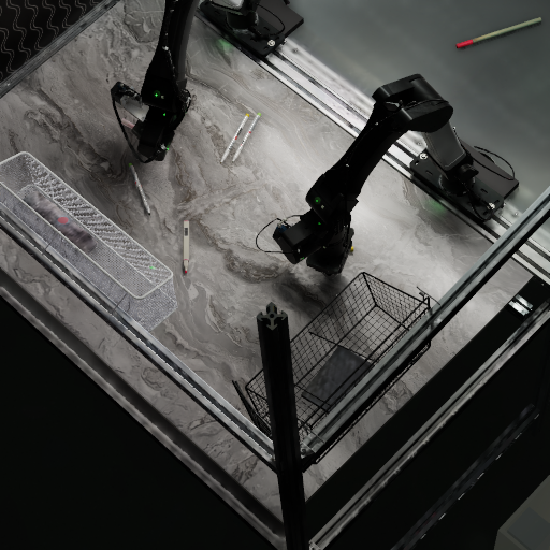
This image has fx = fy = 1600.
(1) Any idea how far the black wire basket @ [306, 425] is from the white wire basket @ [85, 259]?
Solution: 1.6 ft.
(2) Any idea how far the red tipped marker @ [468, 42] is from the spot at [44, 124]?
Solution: 3.0 ft.
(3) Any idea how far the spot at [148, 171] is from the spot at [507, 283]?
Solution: 2.5 ft.
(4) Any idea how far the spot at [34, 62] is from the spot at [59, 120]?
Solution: 0.7 ft.
